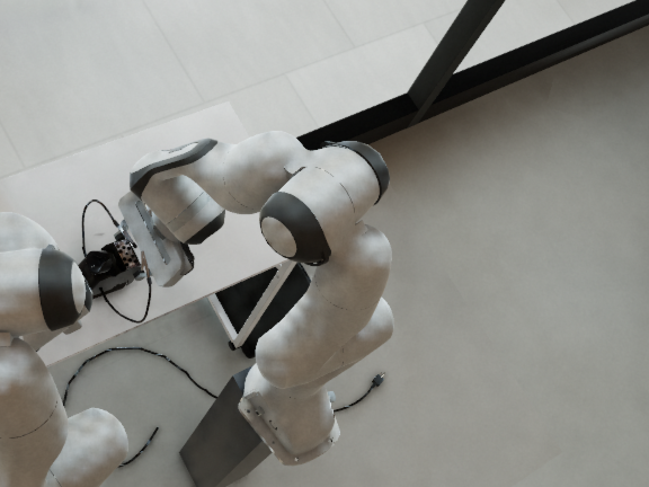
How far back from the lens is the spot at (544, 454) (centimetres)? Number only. 283
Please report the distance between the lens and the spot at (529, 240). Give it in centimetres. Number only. 314
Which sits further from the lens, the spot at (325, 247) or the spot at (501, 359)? spot at (501, 359)
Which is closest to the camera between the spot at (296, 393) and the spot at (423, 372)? spot at (296, 393)
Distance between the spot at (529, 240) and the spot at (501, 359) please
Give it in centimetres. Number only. 45
